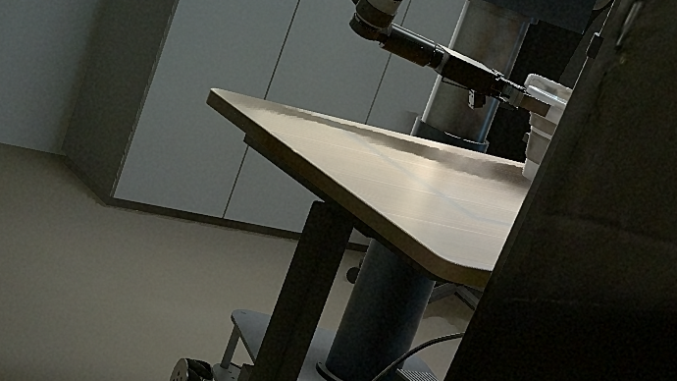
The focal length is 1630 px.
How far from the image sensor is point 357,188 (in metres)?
2.31

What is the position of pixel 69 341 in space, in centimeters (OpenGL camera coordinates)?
(-63.5, -35.6, -384.6)

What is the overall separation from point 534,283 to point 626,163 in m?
0.20

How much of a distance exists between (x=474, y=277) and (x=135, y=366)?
1.88 meters

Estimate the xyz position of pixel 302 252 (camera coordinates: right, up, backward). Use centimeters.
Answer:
(-5.2, -9.1, -237.8)

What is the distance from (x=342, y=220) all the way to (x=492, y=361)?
337 millimetres

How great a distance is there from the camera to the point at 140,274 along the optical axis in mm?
4532

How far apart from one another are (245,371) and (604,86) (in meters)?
1.57

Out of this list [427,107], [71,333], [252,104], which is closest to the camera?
[252,104]

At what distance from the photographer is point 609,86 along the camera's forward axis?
79.11 inches

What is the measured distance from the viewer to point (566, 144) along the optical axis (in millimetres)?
2013

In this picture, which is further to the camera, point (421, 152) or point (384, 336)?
point (384, 336)

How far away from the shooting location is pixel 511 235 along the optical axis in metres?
2.08

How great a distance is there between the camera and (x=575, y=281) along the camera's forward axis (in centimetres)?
215.1

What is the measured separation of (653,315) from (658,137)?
29.4 cm

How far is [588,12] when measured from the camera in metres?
3.22

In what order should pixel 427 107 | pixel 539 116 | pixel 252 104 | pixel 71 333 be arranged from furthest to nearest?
pixel 71 333 → pixel 427 107 → pixel 539 116 → pixel 252 104

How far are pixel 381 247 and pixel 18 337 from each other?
96.0 cm

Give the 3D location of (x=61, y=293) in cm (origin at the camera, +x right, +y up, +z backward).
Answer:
(-70.6, -26.1, -415.3)

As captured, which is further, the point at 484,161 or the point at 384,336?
the point at 384,336

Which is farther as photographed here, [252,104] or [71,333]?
[71,333]

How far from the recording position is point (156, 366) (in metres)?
3.88

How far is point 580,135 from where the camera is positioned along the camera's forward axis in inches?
79.52
